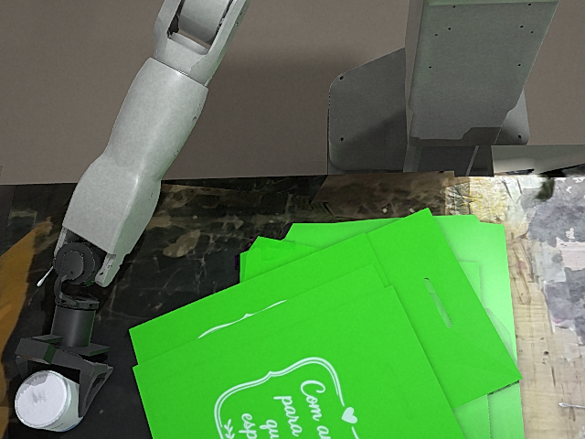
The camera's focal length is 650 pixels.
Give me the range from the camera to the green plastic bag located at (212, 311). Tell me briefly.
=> The green plastic bag located at (212, 311) sits about 1.009 metres away.
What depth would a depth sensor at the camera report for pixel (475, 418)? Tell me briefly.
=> The camera is 0.900 metres from pixel (475, 418).
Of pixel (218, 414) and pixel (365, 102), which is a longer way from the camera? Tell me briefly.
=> Pixel (365, 102) is further away.
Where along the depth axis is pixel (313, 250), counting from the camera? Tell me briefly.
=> 1.033 metres, roughly.
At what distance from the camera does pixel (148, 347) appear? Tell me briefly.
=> About 1.002 metres from the camera.
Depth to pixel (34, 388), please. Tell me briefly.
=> It's roughly 0.924 metres from the lens.
